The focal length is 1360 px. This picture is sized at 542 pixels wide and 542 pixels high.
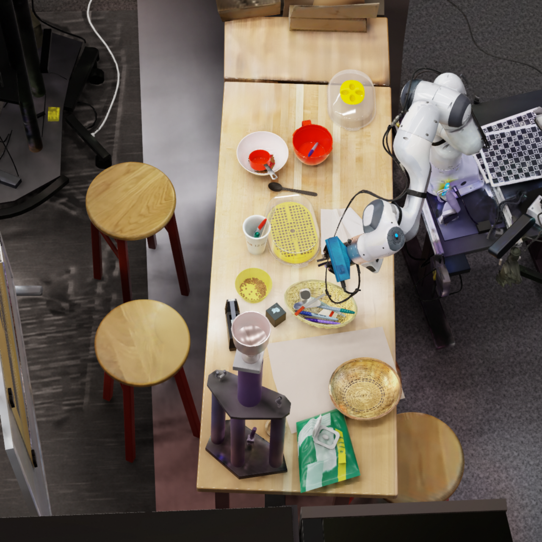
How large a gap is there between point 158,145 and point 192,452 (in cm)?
141.2

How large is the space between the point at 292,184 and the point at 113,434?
4.188 feet

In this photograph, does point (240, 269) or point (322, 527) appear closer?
point (322, 527)

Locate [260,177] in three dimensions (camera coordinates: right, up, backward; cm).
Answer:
(-3.5, 31.8, -461.2)

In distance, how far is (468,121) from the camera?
4.335m

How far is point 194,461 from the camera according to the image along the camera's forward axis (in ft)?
16.823

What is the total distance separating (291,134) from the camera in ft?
15.423

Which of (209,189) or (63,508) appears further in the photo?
(209,189)

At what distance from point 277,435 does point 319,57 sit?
1.608 m

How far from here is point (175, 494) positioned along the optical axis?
5.064 m

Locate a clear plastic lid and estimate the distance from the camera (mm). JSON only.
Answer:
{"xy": [353, 106], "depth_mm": 4706}

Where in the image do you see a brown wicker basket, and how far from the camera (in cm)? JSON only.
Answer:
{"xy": [339, 369], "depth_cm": 420.8}

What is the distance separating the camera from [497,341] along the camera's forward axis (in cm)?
537.3

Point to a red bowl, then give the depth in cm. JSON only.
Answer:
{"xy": [307, 129], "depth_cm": 464.3}

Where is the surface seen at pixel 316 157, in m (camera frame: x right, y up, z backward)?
(0.152, 0.382, -4.560)

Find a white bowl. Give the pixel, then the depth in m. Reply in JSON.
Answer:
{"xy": [280, 151], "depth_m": 4.613}

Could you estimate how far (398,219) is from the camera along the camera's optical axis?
404.3cm

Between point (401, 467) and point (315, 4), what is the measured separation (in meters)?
1.691

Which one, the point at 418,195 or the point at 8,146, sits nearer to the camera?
the point at 418,195

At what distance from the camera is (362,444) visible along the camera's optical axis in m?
4.146

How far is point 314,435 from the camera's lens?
4068 millimetres

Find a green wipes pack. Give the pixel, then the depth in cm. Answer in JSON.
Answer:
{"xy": [320, 446], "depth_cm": 408.7}
